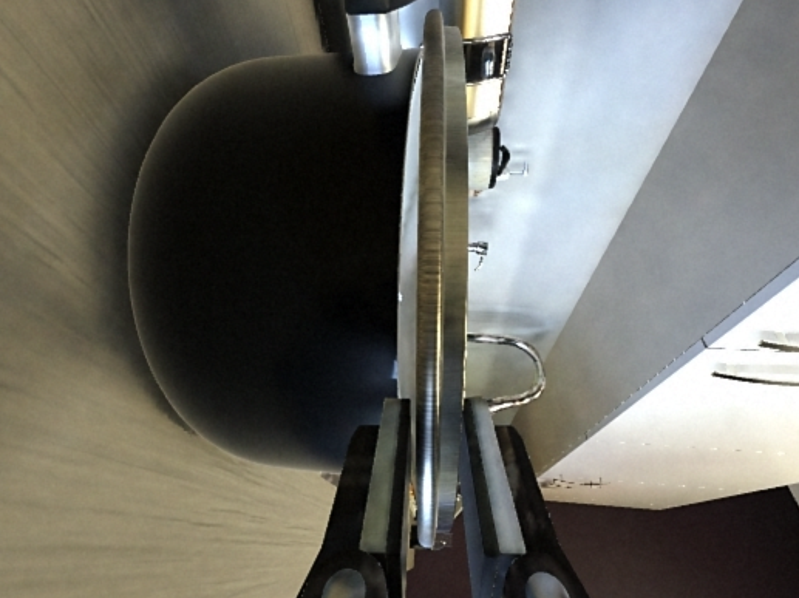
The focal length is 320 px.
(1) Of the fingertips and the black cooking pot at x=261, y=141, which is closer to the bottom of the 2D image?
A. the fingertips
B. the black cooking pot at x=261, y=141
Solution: A.
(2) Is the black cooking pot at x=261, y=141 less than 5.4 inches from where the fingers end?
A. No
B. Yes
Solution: B.
